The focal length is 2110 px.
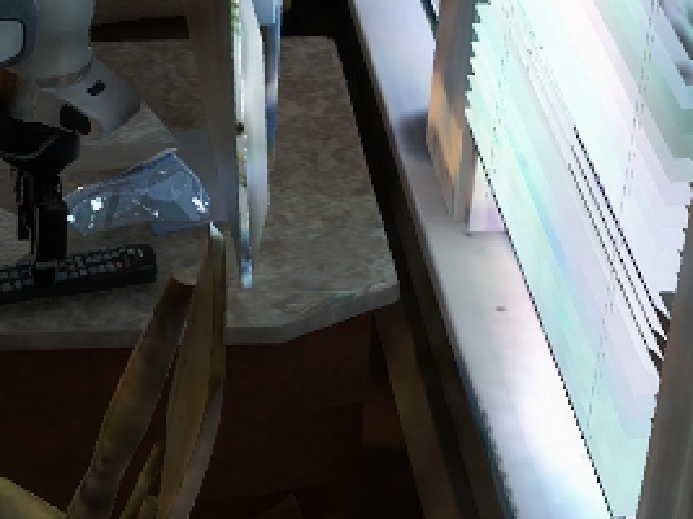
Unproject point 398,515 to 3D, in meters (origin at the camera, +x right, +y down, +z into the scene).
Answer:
(0.062, 0.305, 2.554)

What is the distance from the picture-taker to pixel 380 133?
2912 millimetres

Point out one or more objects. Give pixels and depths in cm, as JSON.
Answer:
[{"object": "clear plastic bag", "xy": [136, 195], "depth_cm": 199.7}, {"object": "black remote control", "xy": [133, 263], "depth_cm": 194.7}, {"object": "monitor", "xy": [240, 115], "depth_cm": 170.2}]

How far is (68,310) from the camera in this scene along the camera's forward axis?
1927mm

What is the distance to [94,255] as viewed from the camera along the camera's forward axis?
195.4 cm

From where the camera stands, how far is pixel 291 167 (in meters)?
2.149

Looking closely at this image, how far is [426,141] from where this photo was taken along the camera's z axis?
229.9 cm

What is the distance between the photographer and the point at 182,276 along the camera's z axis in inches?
56.92

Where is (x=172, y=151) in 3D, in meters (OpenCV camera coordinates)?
(-0.168, -0.104, 2.037)

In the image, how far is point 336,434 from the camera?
6.845ft

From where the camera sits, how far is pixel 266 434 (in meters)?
2.053

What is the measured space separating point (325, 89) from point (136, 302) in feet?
1.443
